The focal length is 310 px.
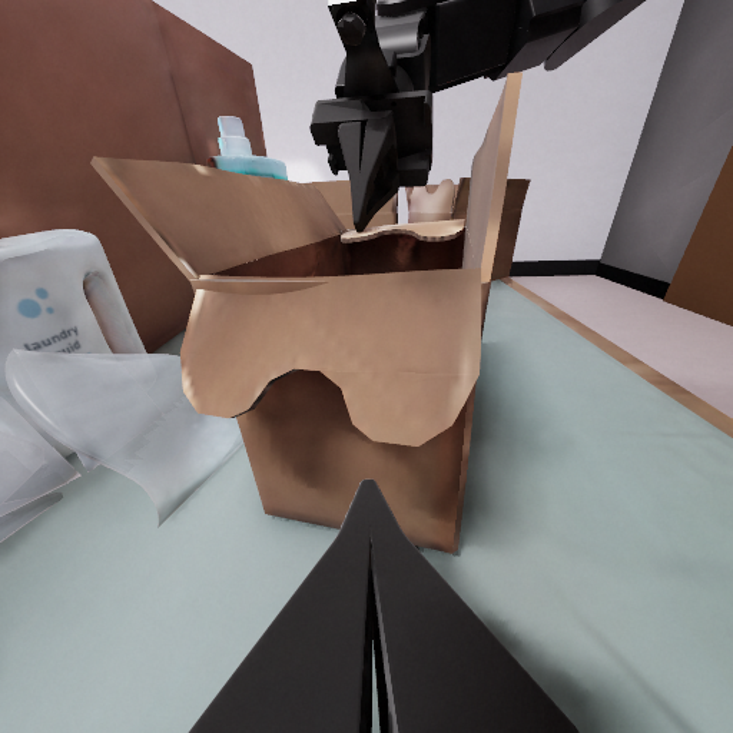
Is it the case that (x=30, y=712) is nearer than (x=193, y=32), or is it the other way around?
(x=30, y=712)

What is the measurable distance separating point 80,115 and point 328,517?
46.3 centimetres

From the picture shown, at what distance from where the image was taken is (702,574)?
155 millimetres

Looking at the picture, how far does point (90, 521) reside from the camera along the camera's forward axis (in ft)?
0.627

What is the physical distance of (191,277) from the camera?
0.123 meters

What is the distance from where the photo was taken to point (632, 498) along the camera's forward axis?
7.65 inches

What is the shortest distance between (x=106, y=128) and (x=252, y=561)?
1.569 ft

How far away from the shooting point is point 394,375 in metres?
0.093

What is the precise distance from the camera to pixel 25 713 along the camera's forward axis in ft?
0.392

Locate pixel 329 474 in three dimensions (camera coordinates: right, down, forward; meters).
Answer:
(-0.019, 0.055, 0.158)

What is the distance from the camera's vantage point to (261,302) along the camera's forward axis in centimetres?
11.5

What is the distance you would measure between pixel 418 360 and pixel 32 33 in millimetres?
469

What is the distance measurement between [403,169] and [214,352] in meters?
0.262

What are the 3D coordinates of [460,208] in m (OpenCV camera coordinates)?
(0.164, -0.277, 0.540)

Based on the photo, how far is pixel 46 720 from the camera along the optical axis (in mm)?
118

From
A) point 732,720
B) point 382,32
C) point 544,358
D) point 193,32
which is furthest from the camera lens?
point 193,32

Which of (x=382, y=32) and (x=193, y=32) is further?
(x=193, y=32)
